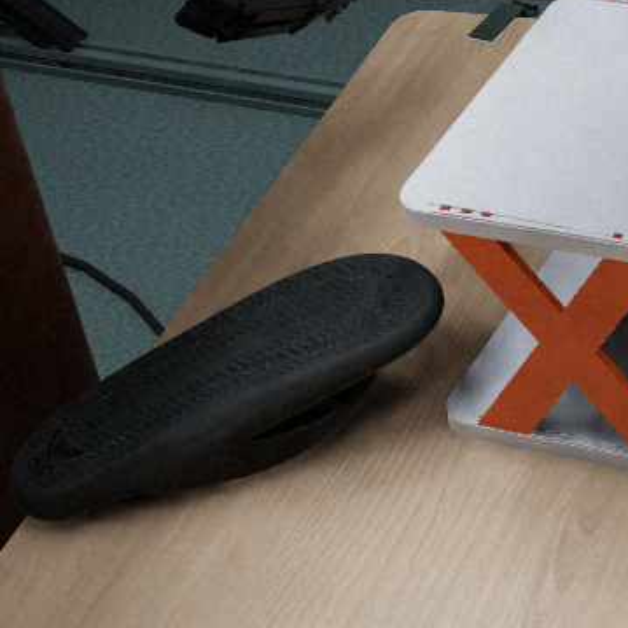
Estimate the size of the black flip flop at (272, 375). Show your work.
Physical size ≈ 28.5 cm
Edges: (24, 513), (438, 283)
Size in the image = √((438 − 24)² + (513 − 283)²) = 474 px
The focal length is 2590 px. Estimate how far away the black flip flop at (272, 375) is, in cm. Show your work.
Distance from the camera = focal length × physical size ÷ size in the image = 2590 × 28.5 ÷ 474 = 155.7 cm
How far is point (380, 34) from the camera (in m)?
3.145
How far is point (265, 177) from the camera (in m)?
2.931
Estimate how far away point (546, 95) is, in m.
1.563
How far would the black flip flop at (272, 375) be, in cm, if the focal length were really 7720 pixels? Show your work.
Distance from the camera = focal length × physical size ÷ size in the image = 7720 × 28.5 ÷ 474 = 464.2 cm
